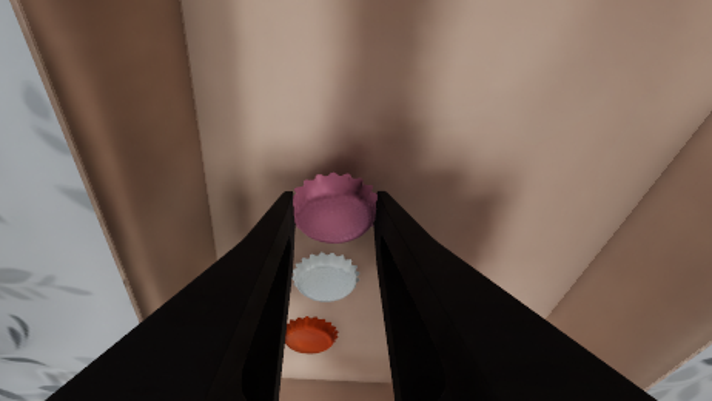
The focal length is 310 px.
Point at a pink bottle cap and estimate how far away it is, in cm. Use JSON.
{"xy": [339, 221], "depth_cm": 10.1}
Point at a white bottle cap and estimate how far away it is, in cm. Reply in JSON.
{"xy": [321, 281], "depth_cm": 13.5}
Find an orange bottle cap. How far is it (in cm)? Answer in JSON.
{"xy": [315, 332], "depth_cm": 15.7}
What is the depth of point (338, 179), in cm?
9.7
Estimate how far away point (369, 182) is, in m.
0.114
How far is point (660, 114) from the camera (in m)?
0.099
